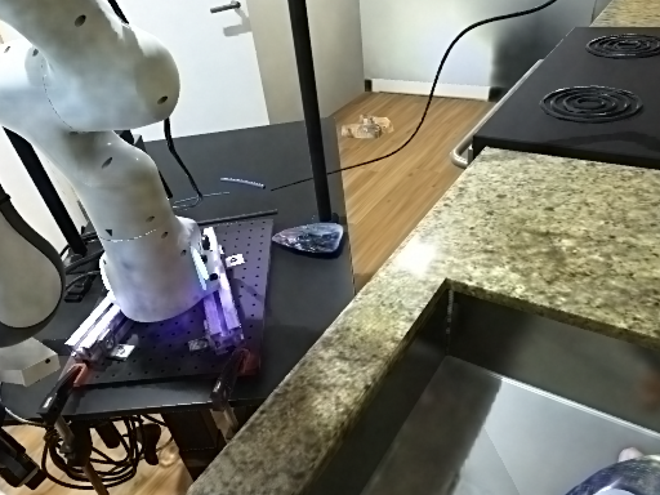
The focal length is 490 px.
1. the depth at the spot at pixel column 270, row 160?
around 128.2 cm
2. Find the real distance, not the image one, between the spot at pixel column 291, row 253 and the spot at pixel column 192, row 68.
around 144.1 cm
3. Looking at this photo, what's the depth of the spot at pixel column 192, row 68?
around 206.5 cm
4. does the camera sit more than 40 cm from the spot at pixel column 291, row 253
yes
5. What's the distance from my viewpoint to the spot at pixel column 650, row 74?
around 110.3 cm
6. How far does the spot at pixel column 218, row 422 lie from the point of view of this shot?
around 150.9 cm
